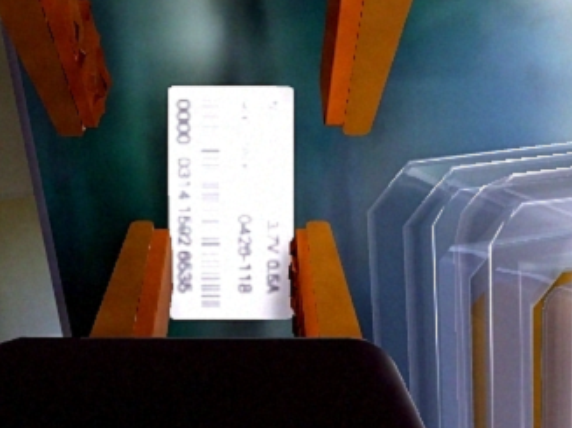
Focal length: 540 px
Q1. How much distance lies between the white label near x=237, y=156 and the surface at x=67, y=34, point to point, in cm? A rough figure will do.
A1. 4 centimetres

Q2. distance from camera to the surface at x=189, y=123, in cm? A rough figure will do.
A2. 10 centimetres

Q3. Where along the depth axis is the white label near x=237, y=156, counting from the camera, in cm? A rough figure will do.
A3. 10 centimetres

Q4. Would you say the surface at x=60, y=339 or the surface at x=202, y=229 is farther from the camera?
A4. the surface at x=202, y=229

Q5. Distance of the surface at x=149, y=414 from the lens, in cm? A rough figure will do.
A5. 2 centimetres

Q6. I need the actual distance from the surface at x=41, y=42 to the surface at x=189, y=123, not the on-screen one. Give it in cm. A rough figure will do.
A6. 3 centimetres

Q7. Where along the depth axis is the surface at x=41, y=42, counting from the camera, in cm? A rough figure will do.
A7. 7 centimetres

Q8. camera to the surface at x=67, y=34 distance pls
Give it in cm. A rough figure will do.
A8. 7 centimetres

